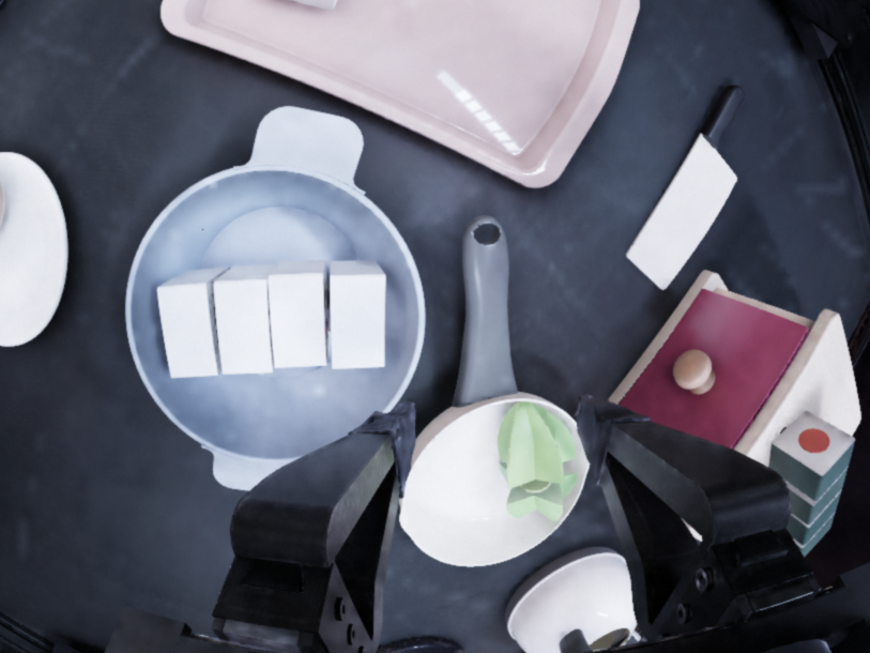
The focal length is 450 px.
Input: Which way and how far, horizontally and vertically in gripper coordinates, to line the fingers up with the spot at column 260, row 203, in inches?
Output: To line the gripper up with the spot at column 260, row 203 in its own frame, it should move 4.0 in to the left and 2.3 in up.
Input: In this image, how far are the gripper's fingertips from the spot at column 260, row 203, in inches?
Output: About 5.3 in.
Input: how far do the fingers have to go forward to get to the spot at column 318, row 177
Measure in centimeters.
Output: The spot at column 318, row 177: 3.2 cm.
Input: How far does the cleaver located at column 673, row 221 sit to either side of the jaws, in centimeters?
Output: Close to 12.2 cm to the right.
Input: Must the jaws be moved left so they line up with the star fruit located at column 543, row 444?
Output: no
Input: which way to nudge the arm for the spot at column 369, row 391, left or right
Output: Left, no doubt.
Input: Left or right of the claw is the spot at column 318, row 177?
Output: Left, no doubt.
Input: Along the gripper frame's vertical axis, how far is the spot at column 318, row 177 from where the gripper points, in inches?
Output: The TCP, moving up or down in the gripper's frame to center on the spot at column 318, row 177, needs to go 2.8 in up.
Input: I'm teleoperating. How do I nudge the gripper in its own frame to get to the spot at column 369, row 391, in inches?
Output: Move 2.1 in to the left, 0.9 in down and 1.7 in forward.
